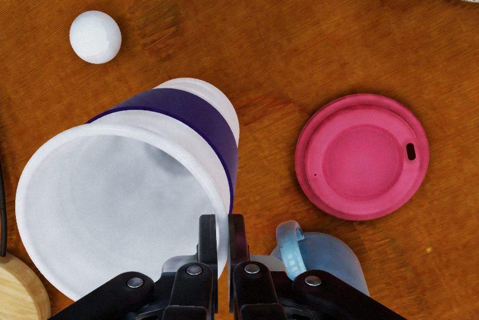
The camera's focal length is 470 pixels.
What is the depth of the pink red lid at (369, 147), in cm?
33.3
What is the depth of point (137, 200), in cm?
28.9
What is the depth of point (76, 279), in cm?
22.1
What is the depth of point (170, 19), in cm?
35.4
